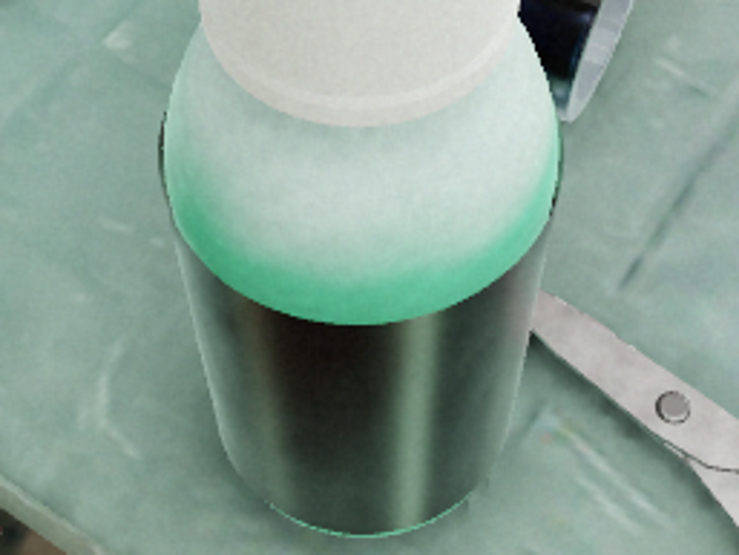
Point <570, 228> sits 239 mm from the camera.
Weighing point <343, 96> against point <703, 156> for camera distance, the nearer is point <343, 96>.
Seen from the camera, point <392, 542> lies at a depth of 210 mm.
